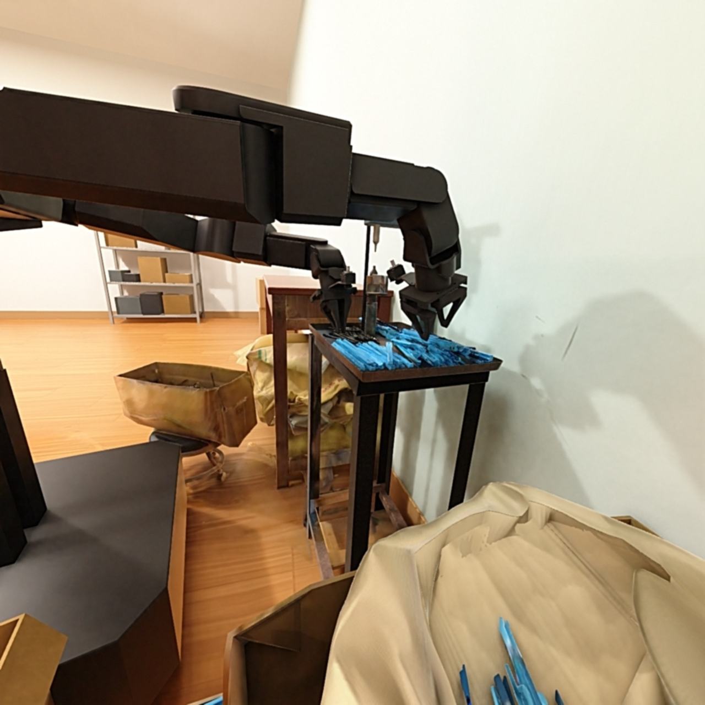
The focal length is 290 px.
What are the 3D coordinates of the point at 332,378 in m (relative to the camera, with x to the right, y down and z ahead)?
(-0.078, 0.100, 1.133)

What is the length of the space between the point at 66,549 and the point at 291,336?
1033mm

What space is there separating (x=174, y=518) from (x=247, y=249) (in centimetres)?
66.8

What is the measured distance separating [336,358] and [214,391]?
23.95 inches

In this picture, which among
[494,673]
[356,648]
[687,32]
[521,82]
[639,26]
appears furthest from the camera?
[521,82]

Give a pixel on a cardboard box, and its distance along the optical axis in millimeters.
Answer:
(177, 408), 1013 millimeters

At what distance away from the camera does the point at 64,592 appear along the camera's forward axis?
1.692 feet

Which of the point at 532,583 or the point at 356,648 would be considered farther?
the point at 532,583

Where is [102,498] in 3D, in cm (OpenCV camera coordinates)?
(-61.9, 36.3, 72.0)

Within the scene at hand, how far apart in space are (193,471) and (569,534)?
1.30 meters

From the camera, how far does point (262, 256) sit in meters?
0.73

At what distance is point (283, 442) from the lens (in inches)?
42.14

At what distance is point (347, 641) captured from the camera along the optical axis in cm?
19.4

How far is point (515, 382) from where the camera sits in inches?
21.69

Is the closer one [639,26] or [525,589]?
[525,589]

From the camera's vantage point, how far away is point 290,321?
0.95 meters

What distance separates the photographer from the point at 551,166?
468 millimetres

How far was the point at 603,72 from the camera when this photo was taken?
394 millimetres
